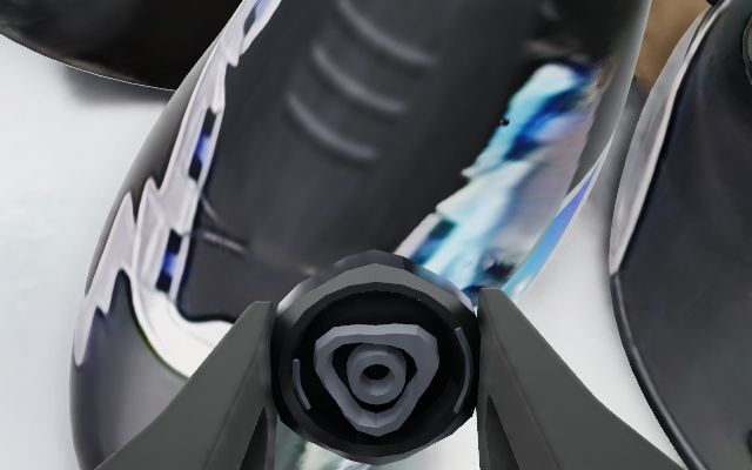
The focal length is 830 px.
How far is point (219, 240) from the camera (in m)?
0.238
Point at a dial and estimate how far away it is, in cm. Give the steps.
Pixel: (356, 326)
Edges: (375, 249), (375, 466)
Size in the image = 466 - 249 = 217 px
True size ≈ 3.2 cm
Depth = focal length * true size / size in the image = 830 * 3.2 / 217 = 12.2 cm
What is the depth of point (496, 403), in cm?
10.1
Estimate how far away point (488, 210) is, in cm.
23.3
